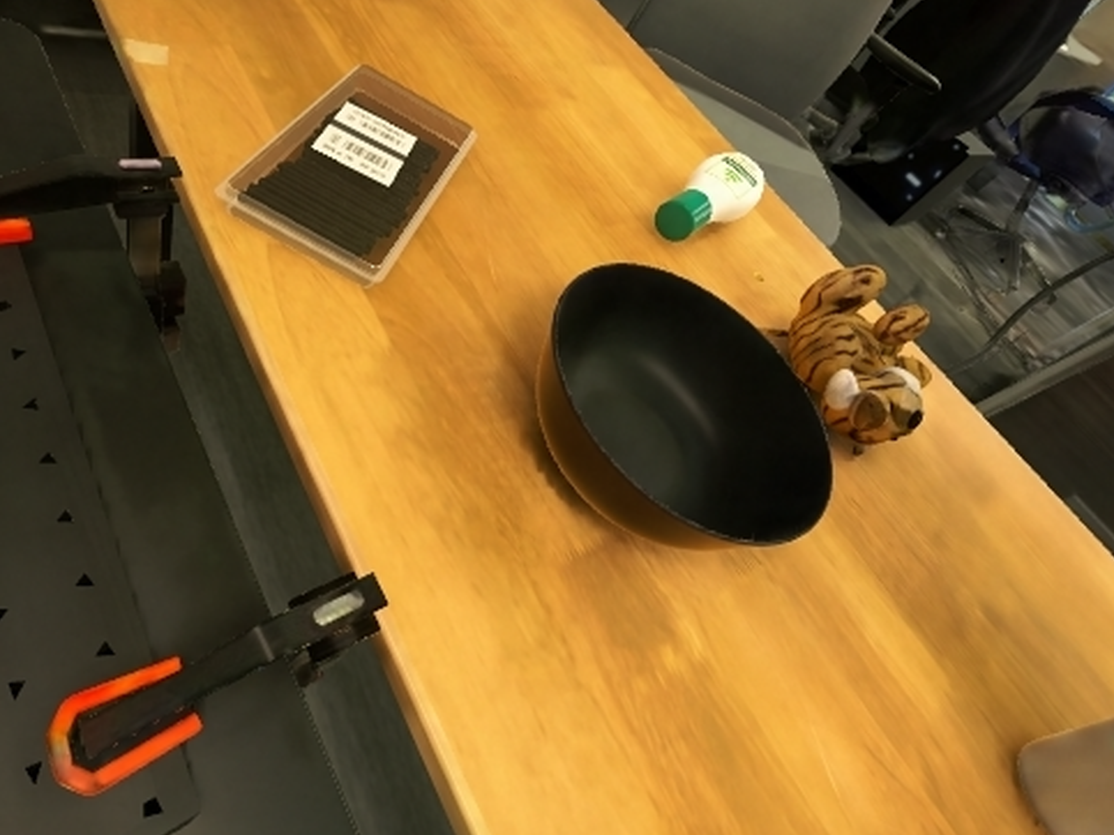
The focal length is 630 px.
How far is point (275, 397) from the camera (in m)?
0.308
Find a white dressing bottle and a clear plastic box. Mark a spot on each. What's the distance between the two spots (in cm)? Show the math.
White dressing bottle: at (716, 192), depth ≈ 54.2 cm
Clear plastic box: at (340, 146), depth ≈ 39.8 cm
Difference in the image plane ≈ 29.4 cm
Depth difference = 54.2 - 39.8 = 14.4 cm
Total distance = sqrt(difference in the image plane^2 + depth difference^2) = sqrt(29.4^2 + 14.4^2) = 32.7 cm
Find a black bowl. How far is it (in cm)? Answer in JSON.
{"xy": [690, 379], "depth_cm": 40.7}
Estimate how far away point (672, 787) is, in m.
0.271
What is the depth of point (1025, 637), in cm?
42.3
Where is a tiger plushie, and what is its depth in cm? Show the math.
Position in the image: (886, 395)
Opposite edges: (814, 283), (919, 423)
Size in pixels = sqrt((919 - 814)^2 + (423 - 283)^2) = 175 px
True size ≈ 12.1 cm
Distance from the camera = focal length * true size / size in pixels = 630 * 12.1 / 175 = 43.6 cm
